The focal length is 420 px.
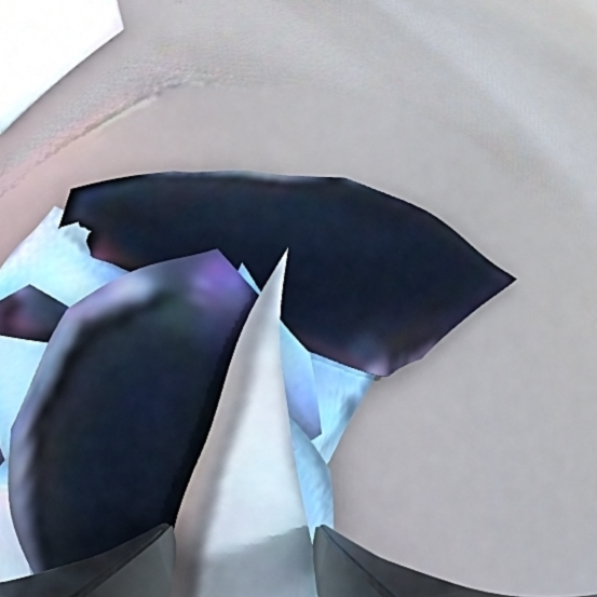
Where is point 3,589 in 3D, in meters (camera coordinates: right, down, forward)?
(-0.038, 0.038, 0.036)

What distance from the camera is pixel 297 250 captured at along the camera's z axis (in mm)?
172

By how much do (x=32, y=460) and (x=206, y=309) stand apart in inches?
3.20

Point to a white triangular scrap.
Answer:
(239, 567)

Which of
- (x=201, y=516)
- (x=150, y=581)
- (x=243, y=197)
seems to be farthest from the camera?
(x=243, y=197)

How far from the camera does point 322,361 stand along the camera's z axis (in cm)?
15.9

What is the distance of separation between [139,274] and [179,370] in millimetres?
36

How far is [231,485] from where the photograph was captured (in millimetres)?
108

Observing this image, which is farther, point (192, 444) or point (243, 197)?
point (243, 197)

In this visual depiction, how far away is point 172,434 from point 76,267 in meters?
0.077

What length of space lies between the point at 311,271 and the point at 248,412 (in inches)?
2.78

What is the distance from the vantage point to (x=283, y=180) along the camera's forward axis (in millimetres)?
190

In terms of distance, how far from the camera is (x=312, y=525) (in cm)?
12.8

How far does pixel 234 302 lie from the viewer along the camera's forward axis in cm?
13.7

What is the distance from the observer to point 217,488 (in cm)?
10.8

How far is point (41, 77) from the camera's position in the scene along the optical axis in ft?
0.642

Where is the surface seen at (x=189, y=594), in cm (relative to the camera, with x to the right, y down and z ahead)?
(-2.9, 8.2, 9.4)

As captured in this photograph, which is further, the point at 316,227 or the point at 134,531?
the point at 316,227
